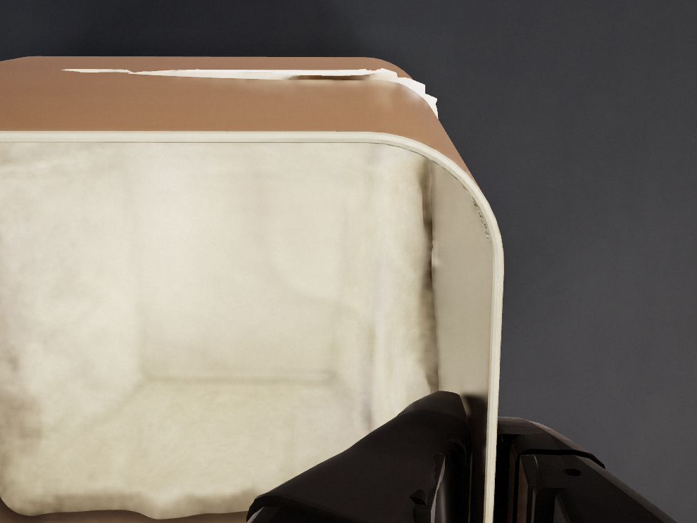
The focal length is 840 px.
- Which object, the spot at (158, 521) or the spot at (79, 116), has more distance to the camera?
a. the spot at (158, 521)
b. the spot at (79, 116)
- a. the spot at (158, 521)
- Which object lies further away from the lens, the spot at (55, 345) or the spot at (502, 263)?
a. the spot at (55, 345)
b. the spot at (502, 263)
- a. the spot at (55, 345)
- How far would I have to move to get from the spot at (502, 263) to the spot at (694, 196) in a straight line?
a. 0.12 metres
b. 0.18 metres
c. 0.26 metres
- a. 0.12 metres
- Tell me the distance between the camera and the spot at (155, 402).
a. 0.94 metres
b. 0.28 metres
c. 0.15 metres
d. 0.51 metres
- c. 0.15 metres
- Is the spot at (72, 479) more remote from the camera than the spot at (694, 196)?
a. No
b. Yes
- a. No
